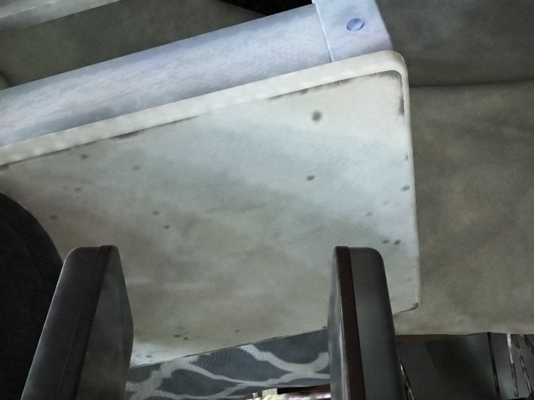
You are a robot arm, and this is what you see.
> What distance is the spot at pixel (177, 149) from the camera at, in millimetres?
326
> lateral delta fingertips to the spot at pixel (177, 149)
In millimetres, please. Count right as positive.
-40
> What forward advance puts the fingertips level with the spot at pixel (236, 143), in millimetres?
207
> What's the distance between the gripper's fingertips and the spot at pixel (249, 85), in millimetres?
225
